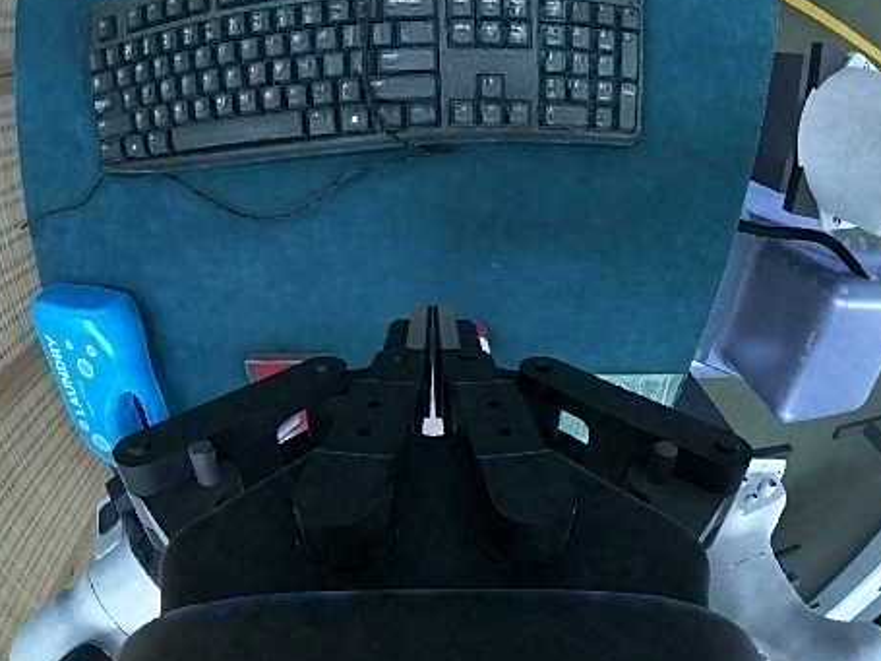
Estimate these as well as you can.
To line up with the black keyboard at (277,53), the gripper must shift left.
For the fingers to line up with the blue pump detergent bottle at (101,338), the hand should shift 0.299 metres left.
Measured from the fingertips, pixel (316,311) is 0.262 metres away.
Measured from the fingertips, pixel (676,322) is 0.346 metres away.
